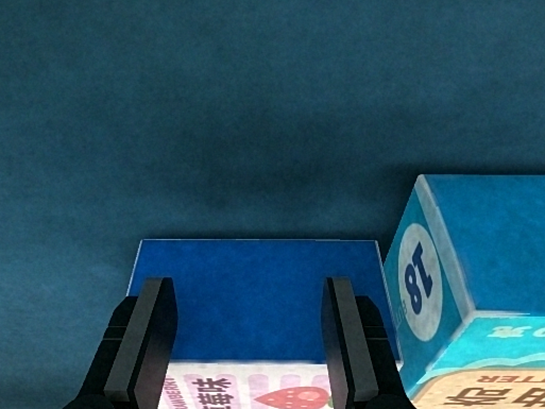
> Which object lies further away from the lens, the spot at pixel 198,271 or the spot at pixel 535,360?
It's the spot at pixel 198,271.
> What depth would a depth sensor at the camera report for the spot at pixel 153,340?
105 millimetres from the camera.
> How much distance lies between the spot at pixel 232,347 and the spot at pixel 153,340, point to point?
Around 38 millimetres, point to point.
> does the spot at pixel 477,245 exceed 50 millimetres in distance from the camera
yes
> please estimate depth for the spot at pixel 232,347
Estimated at 137 millimetres.
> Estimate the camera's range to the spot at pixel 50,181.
Looks like 141 millimetres.
